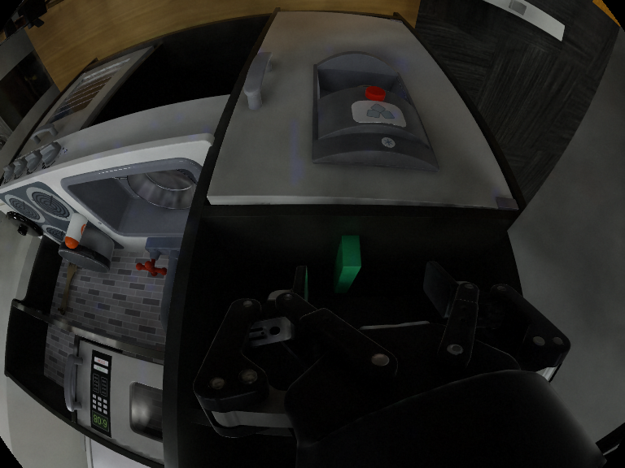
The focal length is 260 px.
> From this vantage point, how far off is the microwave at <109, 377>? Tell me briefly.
The microwave at <109, 377> has a depth from the camera of 25.0cm.
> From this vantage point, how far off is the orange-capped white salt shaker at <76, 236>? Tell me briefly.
The orange-capped white salt shaker at <76, 236> has a depth from the camera of 30.4cm.
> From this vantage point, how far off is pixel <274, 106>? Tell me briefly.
Pixel <274, 106> has a depth from the camera of 23.0cm.
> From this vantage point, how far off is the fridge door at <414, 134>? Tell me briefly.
The fridge door at <414, 134> has a depth from the camera of 19.1cm.
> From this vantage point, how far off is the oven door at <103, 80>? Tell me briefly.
The oven door at <103, 80> has a depth from the camera of 37.9cm.
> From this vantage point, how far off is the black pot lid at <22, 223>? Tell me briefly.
The black pot lid at <22, 223> has a depth from the camera of 31.0cm.
